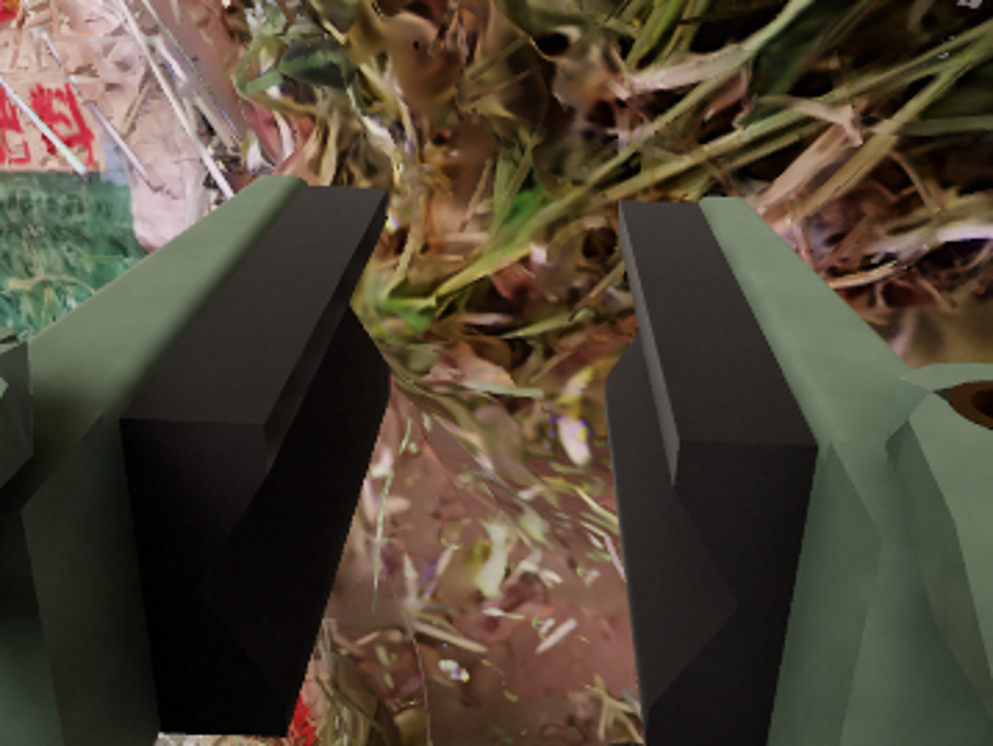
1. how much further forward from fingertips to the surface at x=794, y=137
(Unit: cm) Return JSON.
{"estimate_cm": 31.9}
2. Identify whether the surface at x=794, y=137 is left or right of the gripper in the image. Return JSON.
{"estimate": "right"}
